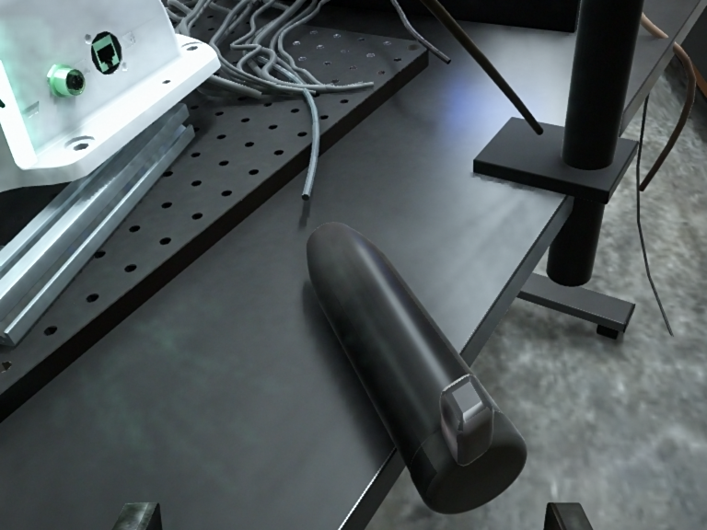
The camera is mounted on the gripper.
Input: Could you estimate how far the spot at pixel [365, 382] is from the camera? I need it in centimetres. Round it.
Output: 25 cm
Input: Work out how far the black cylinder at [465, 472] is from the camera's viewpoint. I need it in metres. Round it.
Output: 0.21 m
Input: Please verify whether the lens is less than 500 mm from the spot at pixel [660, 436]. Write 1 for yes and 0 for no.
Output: 0
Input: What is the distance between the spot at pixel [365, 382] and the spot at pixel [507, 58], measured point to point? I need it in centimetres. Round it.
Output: 36 cm
